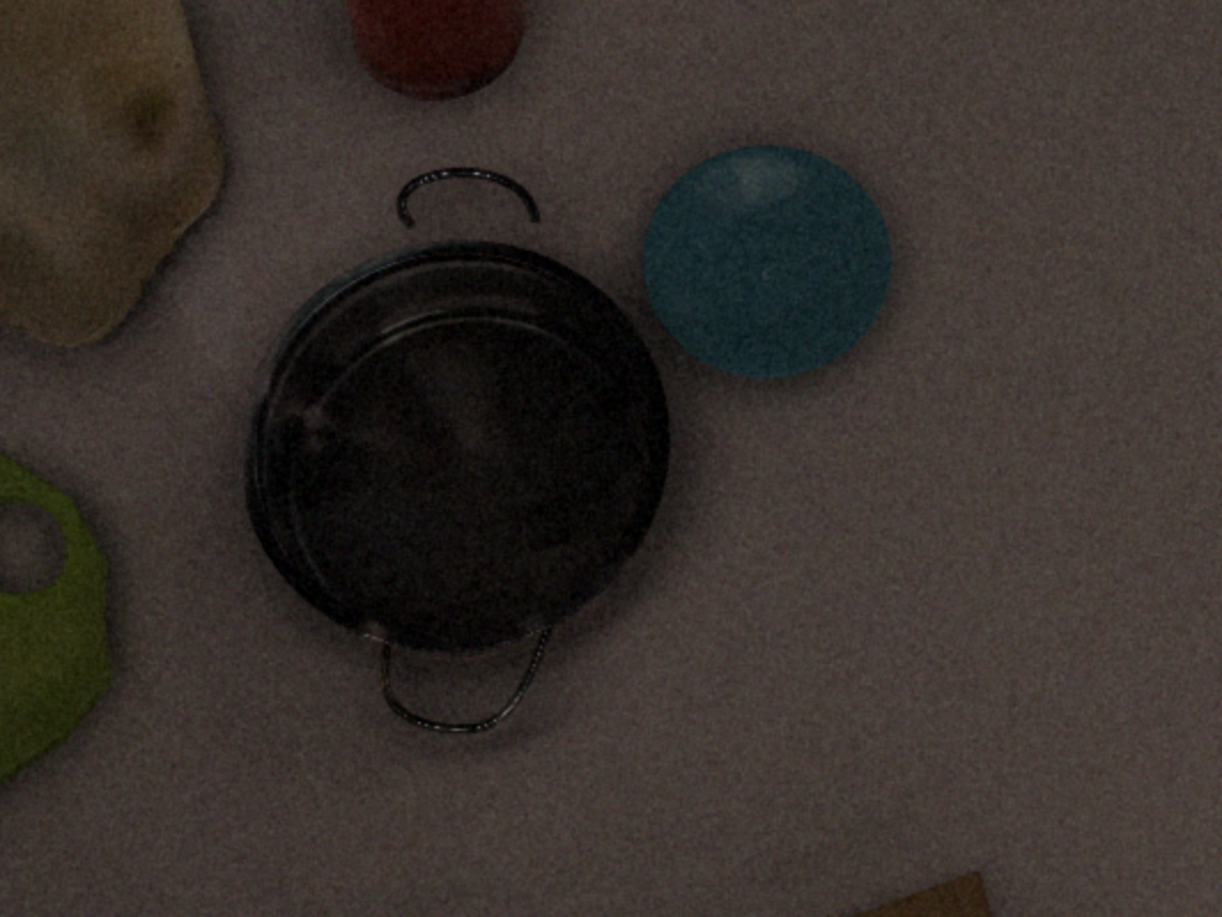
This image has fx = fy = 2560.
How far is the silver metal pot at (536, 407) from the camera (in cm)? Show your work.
Physical span ≈ 9.6 cm
Edge pixels: (311, 604), (613, 302)
Span in the image = √((613 − 311)² + (604 − 302)²) = 427 px
Depth = focal length × physical span ÷ span in the image = 2560 × 9.6 ÷ 427 = 57.6 cm
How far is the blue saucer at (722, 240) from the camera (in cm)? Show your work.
Physical span ≈ 6.0 cm
Edge pixels: (682, 176), (851, 346)
Span in the image = √((851 − 682)² + (346 − 176)²) = 240 px
Depth = focal length × physical span ÷ span in the image = 2560 × 6.0 ÷ 240 = 64.0 cm
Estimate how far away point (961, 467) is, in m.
0.607
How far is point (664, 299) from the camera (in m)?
0.614
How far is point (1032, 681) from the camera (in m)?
0.591
